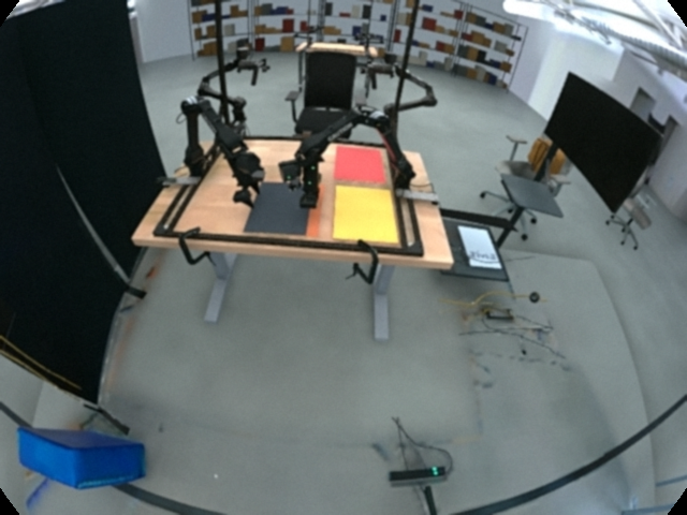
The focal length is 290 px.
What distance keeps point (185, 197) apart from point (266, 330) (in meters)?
0.879

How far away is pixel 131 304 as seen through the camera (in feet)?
5.042

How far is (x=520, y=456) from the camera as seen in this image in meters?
1.142

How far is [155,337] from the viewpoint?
4.689 ft

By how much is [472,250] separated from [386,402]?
1.161m

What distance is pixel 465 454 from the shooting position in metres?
1.178

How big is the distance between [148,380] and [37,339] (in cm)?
70.0

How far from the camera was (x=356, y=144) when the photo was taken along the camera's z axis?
1421mm

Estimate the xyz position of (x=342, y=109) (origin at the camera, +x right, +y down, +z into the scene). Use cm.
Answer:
(-0.5, -145.2, 255.0)

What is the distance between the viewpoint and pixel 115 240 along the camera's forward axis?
1448mm

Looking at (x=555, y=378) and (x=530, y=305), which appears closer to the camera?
(x=555, y=378)

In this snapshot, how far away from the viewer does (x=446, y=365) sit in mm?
1520

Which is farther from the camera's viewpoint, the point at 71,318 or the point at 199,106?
the point at 71,318

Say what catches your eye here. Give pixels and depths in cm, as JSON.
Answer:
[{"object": "blue bin", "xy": [87, 453], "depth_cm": 59.7}, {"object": "power strip", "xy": [425, 471], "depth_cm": 110.0}, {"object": "red paper", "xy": [351, 163], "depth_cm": 129.2}, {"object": "yellow paper", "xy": [367, 222], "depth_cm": 104.0}]

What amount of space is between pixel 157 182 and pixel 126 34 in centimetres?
131.3

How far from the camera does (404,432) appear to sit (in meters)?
1.254

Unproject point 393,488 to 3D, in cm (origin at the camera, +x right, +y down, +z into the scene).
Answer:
(24.5, 113.7, 106.3)

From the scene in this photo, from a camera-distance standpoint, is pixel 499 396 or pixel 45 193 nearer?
pixel 45 193
